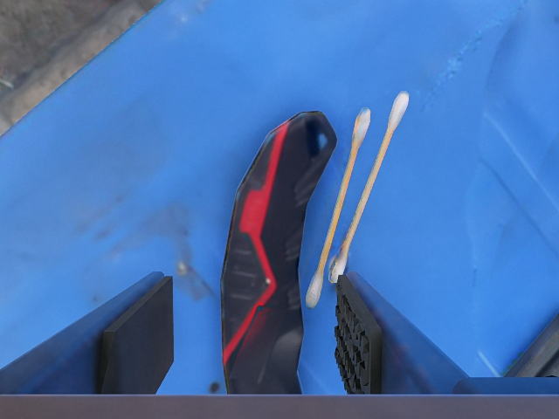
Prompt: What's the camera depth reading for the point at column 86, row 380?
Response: 81 millimetres

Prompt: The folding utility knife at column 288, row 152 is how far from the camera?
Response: 150 millimetres

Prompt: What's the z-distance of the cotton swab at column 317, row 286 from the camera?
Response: 173 millimetres

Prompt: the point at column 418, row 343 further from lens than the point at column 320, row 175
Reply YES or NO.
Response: NO

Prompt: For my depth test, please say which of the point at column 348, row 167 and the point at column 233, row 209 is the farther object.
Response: the point at column 348, row 167

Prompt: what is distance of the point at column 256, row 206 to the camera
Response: 149 millimetres

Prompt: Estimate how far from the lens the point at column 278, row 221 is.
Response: 151 millimetres

